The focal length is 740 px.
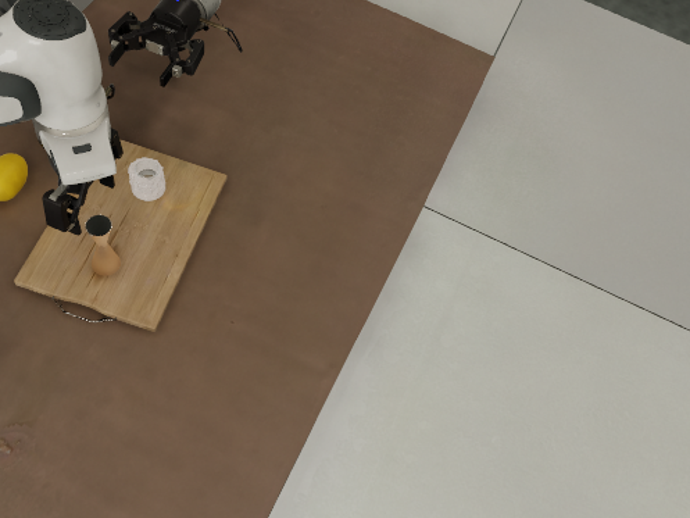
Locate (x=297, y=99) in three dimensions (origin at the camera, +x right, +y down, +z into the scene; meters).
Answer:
(-0.095, -0.320, 1.472)

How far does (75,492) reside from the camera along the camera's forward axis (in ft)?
3.358

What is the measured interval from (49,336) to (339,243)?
0.509m

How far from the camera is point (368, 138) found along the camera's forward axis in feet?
4.765

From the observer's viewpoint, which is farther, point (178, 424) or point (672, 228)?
point (672, 228)

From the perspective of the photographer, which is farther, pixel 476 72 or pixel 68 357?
pixel 476 72

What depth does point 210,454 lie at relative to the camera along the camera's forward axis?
3.557ft

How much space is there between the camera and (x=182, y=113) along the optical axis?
1.403 m

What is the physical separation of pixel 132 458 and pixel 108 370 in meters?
0.145

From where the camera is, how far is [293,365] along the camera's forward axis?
1.180m

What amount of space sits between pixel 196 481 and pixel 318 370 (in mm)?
256

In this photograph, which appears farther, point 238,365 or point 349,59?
point 349,59

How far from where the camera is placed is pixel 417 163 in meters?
1.441

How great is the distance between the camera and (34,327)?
1.134 m

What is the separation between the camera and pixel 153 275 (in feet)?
3.938

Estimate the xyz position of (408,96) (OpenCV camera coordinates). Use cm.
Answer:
(13.2, -33.6, 152.9)

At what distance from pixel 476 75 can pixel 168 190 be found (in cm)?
72.3
